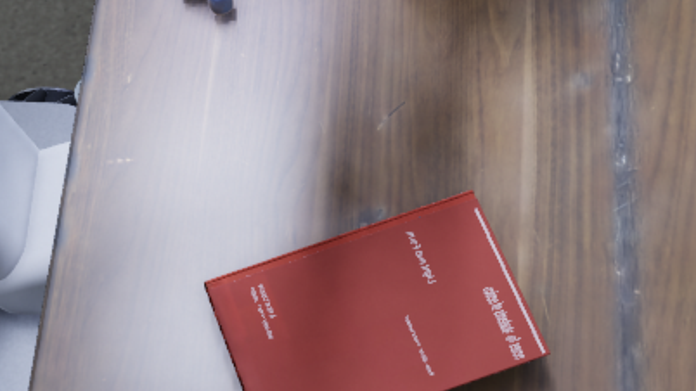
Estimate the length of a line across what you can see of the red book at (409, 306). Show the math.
Real span ≈ 23.7 cm
Opposite edges: (233, 368), (510, 271)
Span in the image = √((510 - 233)² + (368 - 271)²) = 293 px
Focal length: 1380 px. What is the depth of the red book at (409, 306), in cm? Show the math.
Distance = focal length × real span / span in the image = 1380 × 23.7 / 293 = 111.6 cm
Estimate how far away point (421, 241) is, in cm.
113.2
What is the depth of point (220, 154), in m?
1.221
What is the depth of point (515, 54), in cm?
123.7
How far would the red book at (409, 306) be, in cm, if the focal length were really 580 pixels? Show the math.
Distance = focal length × real span / span in the image = 580 × 23.7 / 293 = 46.9 cm
